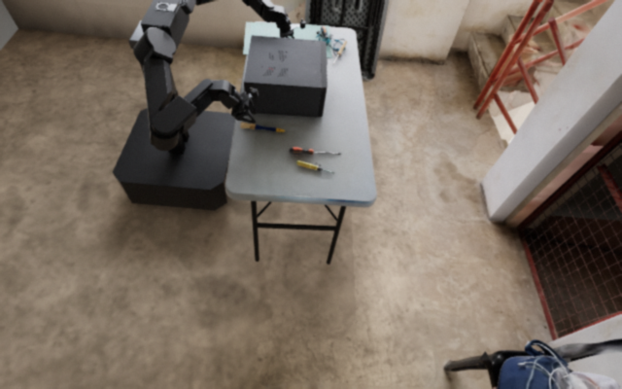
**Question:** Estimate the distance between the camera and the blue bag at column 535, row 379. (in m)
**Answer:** 1.28

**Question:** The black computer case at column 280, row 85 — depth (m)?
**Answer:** 1.58

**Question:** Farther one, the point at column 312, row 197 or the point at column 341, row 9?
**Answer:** point at column 341, row 9

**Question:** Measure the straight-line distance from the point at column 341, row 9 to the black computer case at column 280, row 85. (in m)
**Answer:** 1.49

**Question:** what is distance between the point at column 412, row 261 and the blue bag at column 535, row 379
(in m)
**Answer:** 0.92

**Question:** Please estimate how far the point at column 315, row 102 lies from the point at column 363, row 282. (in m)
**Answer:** 1.01

